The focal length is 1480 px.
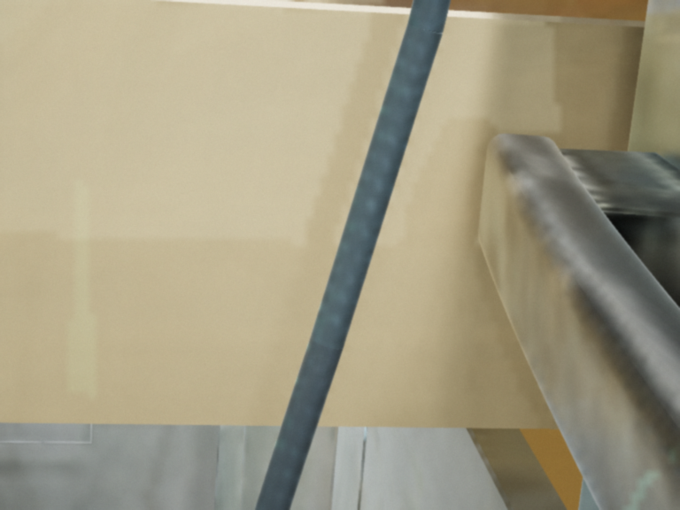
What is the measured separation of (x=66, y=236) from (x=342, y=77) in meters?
0.088

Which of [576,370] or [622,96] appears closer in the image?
[576,370]

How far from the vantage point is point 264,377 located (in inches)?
16.95

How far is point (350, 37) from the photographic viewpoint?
40.3 cm

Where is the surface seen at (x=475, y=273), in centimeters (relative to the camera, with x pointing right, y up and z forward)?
(4.0, -0.5, 42.9)

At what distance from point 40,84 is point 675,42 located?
0.166m

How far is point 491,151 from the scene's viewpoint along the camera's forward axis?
34.8 centimetres

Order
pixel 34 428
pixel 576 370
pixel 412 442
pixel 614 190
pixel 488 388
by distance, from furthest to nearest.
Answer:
pixel 34 428 > pixel 412 442 > pixel 488 388 > pixel 614 190 > pixel 576 370

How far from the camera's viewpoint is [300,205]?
0.416 m

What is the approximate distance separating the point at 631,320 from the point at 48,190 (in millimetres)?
216

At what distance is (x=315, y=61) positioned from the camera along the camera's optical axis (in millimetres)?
403

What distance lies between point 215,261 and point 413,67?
10.7cm

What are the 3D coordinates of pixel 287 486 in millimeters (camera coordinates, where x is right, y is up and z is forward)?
(-13, -56, 357)

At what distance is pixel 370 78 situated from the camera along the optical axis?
0.407 metres

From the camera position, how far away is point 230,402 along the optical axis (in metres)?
0.431

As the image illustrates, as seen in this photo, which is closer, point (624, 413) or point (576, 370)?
point (624, 413)

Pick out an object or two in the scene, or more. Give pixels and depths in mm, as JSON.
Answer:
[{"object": "power cable", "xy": [378, 163], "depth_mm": 340}]

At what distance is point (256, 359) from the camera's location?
42.8cm
